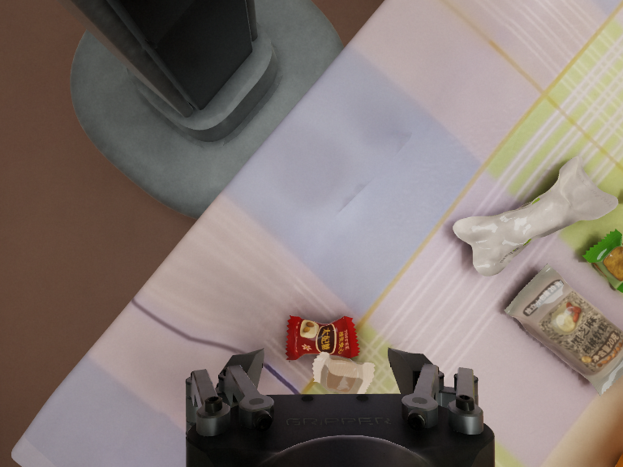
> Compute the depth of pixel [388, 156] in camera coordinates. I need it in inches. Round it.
10in
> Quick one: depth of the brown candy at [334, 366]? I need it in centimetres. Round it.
24cm
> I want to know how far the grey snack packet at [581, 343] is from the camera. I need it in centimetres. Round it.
23cm
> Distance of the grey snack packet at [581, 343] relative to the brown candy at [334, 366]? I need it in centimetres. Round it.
16cm
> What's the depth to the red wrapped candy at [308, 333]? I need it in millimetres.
233mm
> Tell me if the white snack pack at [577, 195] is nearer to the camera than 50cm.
Yes
